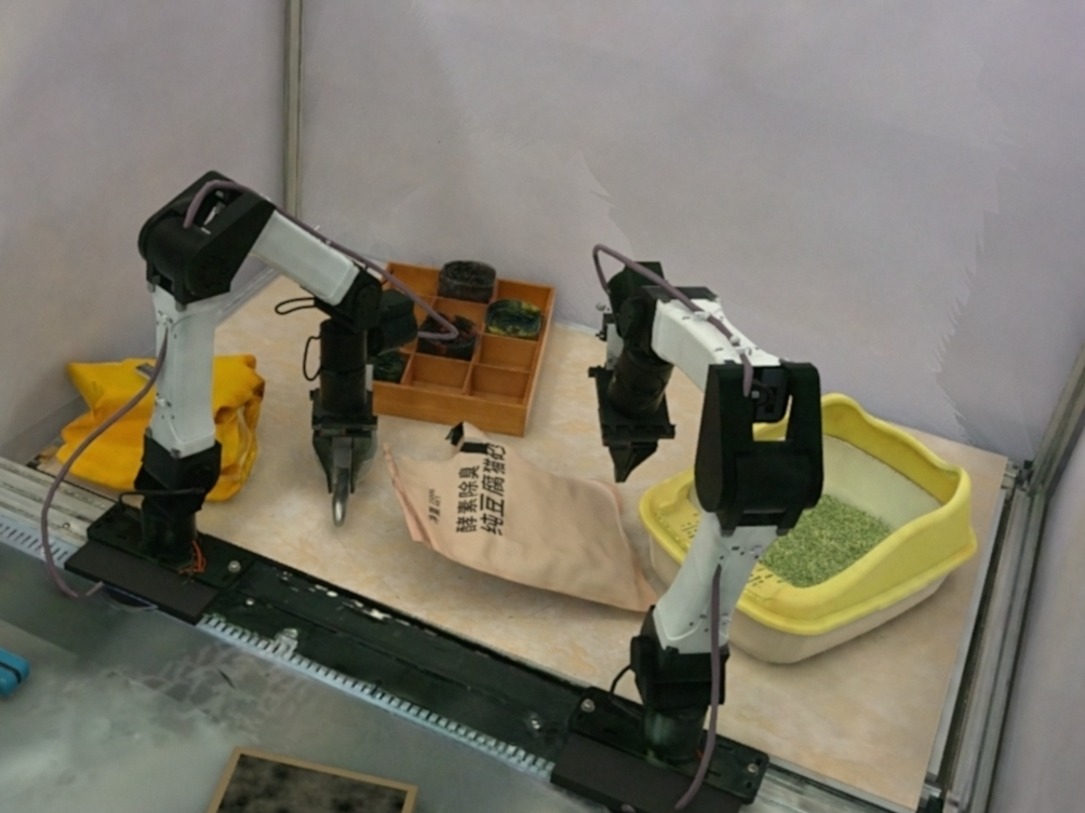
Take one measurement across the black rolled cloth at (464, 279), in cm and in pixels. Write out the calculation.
True size ≈ 8.7 cm
Edges: (438, 275), (494, 285)
Apparent size = √((494 − 438)² + (285 − 275)²) = 57 px
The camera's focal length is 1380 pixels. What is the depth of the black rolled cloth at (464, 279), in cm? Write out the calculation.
Distance from the camera = focal length × true size / apparent size = 1380 × 8.7 / 57 = 210.6 cm
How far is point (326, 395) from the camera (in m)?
1.687
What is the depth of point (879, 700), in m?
1.507
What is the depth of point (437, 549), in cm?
151.7
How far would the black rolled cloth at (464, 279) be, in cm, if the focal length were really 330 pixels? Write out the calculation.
Distance from the camera = focal length × true size / apparent size = 330 × 8.7 / 57 = 50.4 cm
